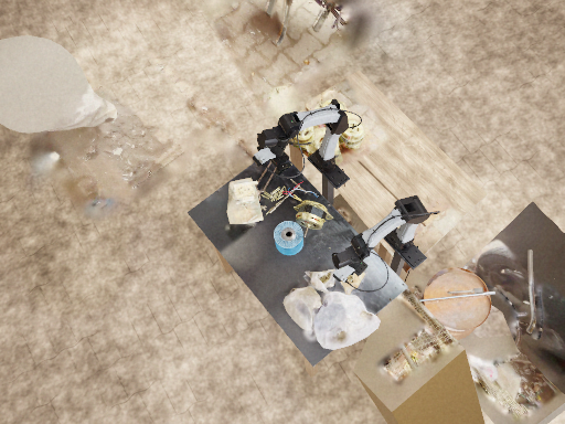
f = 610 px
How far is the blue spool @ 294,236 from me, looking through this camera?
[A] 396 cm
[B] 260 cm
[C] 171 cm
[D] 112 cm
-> B
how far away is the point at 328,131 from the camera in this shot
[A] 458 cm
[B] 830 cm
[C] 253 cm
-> C
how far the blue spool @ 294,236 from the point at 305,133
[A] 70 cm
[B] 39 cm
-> A
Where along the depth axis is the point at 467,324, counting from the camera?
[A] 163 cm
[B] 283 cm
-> B
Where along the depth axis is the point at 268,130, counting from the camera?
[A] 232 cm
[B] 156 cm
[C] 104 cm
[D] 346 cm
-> A
